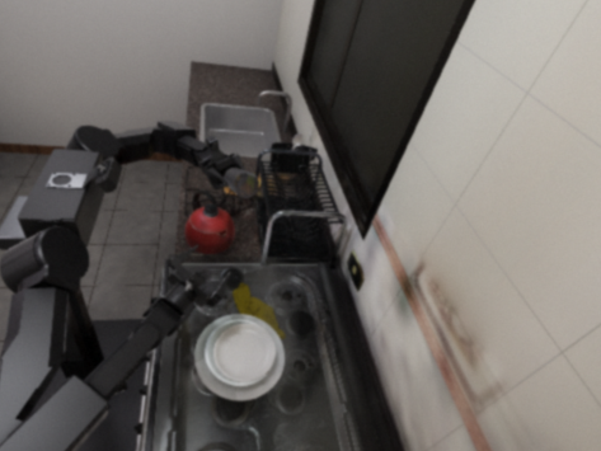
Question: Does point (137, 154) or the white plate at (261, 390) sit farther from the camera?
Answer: point (137, 154)

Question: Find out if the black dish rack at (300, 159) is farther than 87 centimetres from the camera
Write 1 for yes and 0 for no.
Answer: 1

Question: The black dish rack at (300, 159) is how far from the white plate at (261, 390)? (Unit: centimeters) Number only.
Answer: 94.7

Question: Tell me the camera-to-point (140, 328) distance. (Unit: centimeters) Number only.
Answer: 73.6

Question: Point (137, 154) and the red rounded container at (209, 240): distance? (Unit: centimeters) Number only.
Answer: 37.7

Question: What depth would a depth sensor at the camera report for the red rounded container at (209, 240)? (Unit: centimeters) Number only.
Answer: 132.8

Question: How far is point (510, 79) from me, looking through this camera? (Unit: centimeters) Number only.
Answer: 67.1

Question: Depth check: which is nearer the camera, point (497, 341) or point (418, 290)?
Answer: point (497, 341)

